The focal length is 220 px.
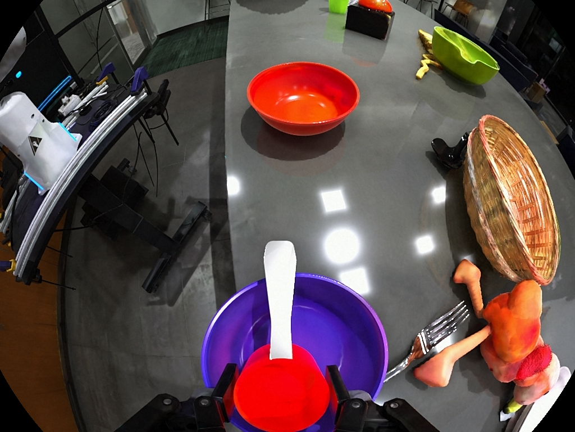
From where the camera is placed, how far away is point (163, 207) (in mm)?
1261

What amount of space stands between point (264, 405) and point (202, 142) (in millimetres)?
1606

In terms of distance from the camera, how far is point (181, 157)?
1.413 metres

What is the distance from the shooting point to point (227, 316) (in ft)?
0.530

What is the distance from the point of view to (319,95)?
29.5 centimetres

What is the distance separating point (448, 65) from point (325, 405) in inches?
24.24

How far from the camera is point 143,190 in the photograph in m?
1.143

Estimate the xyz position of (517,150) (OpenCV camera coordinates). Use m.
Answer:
(0.351, -0.100, 0.203)

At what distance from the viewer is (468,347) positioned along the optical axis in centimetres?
13.6

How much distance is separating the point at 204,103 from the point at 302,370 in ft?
6.497

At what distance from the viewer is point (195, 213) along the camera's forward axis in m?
1.114

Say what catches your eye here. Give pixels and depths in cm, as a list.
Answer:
- orange plush toy [506, 325]: 11.7 cm
- red bowl [310, 87]: 29.4 cm
- brown wicker basket [476, 203]: 17.4 cm
- fork [420, 350]: 16.6 cm
- green bowl [479, 66]: 27.6 cm

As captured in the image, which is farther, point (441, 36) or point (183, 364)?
point (183, 364)

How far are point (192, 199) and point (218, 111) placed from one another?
0.798 metres

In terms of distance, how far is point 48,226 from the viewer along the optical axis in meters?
0.303

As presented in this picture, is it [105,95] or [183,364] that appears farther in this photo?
[183,364]

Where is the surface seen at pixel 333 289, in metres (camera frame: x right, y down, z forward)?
(0.036, 0.058, 0.168)

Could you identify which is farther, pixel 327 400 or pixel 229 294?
pixel 229 294
